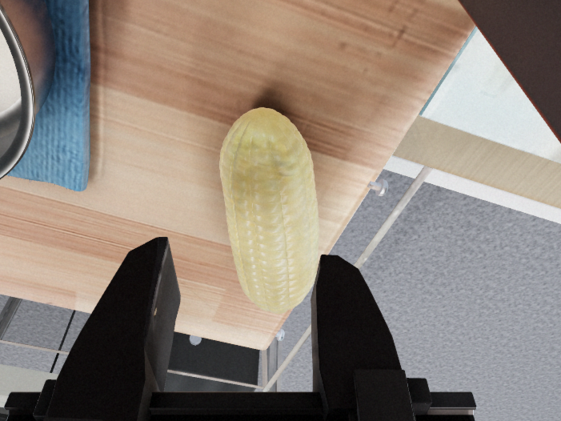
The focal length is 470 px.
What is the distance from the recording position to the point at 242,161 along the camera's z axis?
0.452 feet

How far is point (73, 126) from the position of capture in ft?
0.509

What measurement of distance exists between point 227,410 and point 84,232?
0.129 meters

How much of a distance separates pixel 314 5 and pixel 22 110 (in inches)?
3.35

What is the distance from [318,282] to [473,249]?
0.972m

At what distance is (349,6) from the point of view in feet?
0.436

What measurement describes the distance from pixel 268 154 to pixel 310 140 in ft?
0.112

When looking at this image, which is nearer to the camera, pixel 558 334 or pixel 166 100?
pixel 166 100

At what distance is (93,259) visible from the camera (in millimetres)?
215

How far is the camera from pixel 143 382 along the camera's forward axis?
96 millimetres

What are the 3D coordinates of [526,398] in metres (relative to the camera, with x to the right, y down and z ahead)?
(0.753, 0.574, 1.467)

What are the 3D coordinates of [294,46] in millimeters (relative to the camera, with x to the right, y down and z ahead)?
(4, -50, 142)

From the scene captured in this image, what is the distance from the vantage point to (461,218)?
36.98 inches

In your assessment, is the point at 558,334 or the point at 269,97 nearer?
the point at 269,97

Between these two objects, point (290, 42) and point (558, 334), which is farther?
point (558, 334)

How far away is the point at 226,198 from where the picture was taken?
0.153m

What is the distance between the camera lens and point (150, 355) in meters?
0.106

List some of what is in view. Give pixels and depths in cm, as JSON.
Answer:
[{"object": "yellow corn", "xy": [270, 200], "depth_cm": 14.3}]
